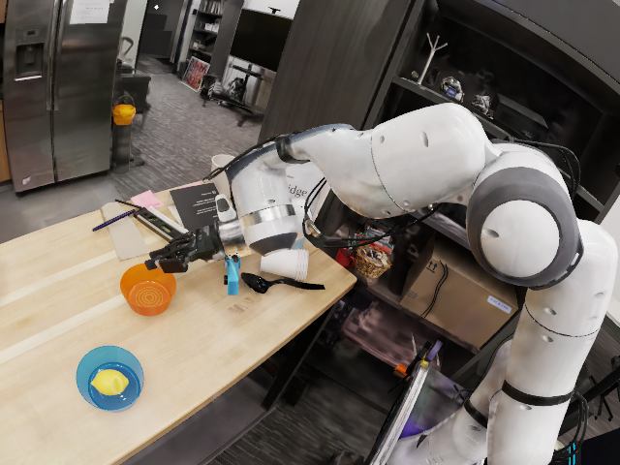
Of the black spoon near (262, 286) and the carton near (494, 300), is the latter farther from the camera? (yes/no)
yes
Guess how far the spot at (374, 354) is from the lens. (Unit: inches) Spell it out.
fifty-five inches
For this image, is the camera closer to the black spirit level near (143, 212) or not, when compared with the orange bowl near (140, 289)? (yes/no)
no
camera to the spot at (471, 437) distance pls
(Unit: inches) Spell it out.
sixteen inches
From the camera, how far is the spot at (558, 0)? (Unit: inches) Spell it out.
twenty-two inches
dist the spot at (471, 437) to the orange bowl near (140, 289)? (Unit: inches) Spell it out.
twenty-eight inches
